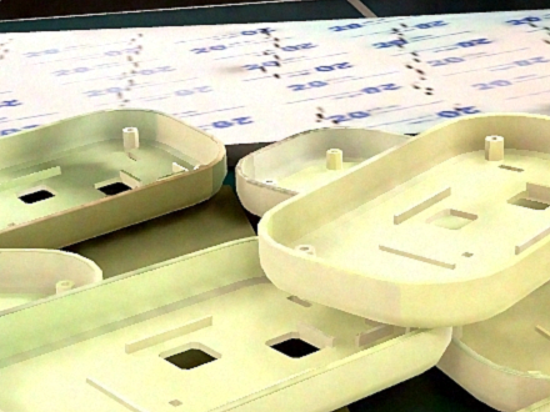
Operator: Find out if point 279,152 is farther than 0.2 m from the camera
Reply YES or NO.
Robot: YES
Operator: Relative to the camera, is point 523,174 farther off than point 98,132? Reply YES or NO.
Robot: NO
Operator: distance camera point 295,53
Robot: 0.490 m
